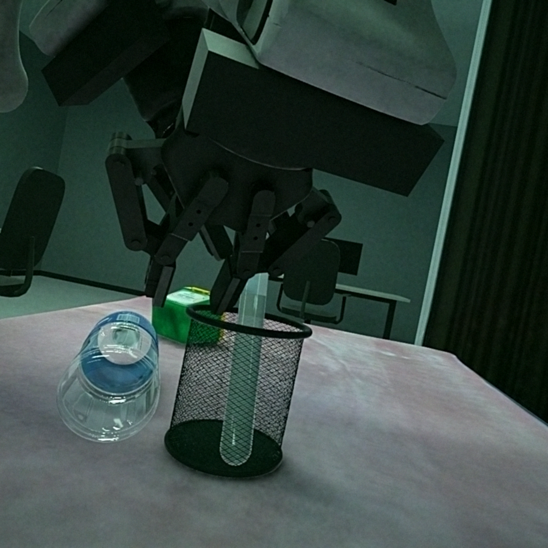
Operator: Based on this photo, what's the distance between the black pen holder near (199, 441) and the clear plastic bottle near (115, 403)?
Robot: About 2.6 inches.
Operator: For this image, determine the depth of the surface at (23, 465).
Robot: About 9.7 inches.
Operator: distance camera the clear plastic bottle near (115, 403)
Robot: About 11.3 inches.
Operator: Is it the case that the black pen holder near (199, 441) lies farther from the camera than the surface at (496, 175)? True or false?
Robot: False.
